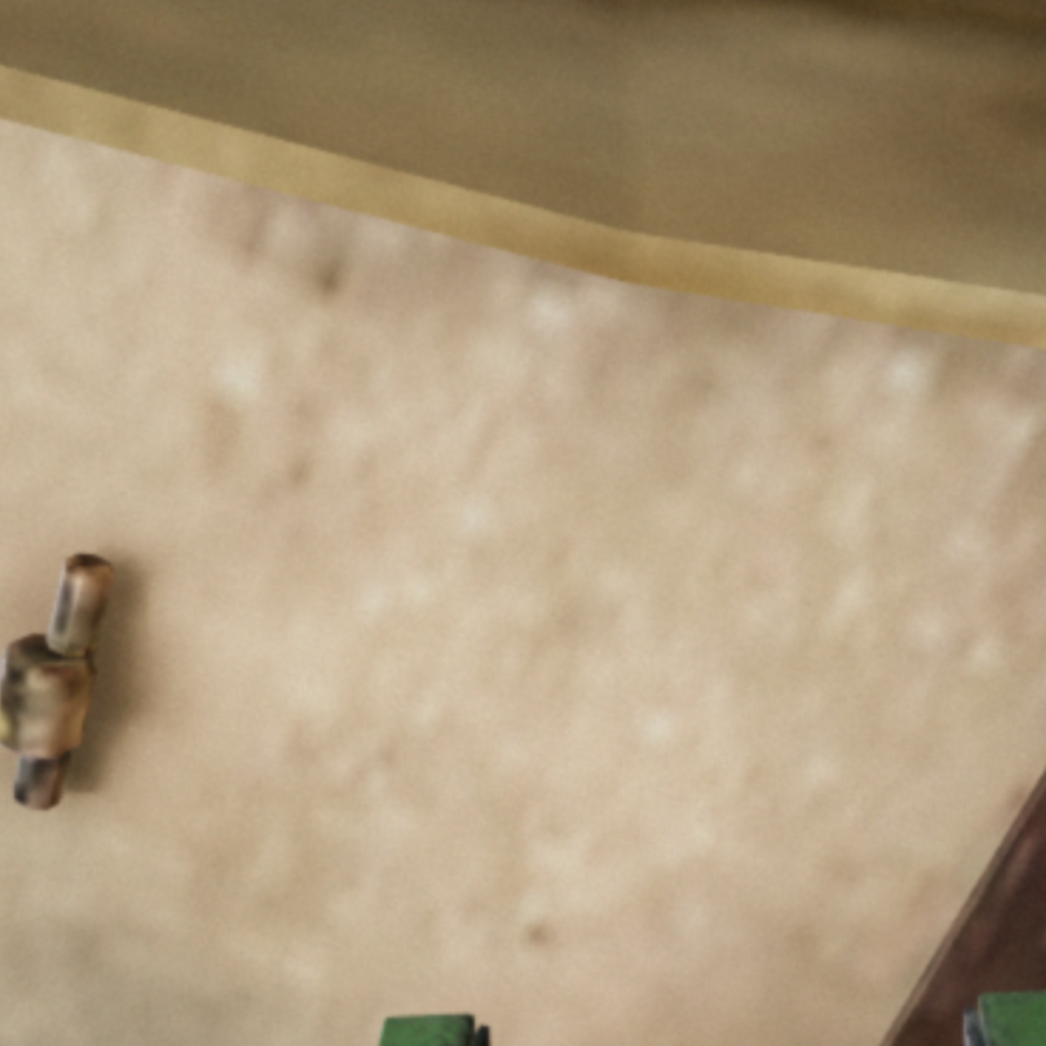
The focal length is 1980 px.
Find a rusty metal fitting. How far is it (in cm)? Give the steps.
Location: (55, 663)
Edges: (0, 669), (93, 688)
Size in pixels = √((93 - 0)² + (688 - 669)²) = 95 px
True size ≈ 1.3 cm
Depth = focal length × true size / size in pixels = 1980 × 1.3 / 95 = 27.1 cm
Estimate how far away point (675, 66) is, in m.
0.209
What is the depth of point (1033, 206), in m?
0.185
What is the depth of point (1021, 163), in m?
0.193
